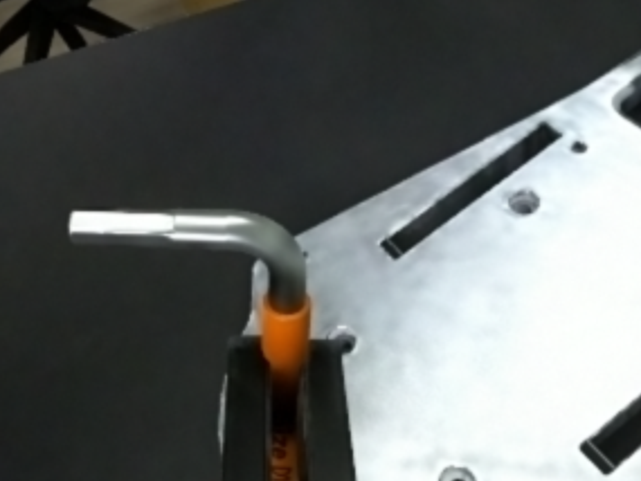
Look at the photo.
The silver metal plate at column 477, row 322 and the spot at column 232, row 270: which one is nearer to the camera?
The silver metal plate at column 477, row 322.

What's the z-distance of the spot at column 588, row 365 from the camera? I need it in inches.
I'd estimate 10.5 in.

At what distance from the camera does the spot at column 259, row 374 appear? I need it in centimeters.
I'd estimate 11.0 cm.

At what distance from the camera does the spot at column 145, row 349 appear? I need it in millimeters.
The depth is 335 mm.

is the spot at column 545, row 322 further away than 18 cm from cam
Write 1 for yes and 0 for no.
1

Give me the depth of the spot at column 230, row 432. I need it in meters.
Looks like 0.102 m.

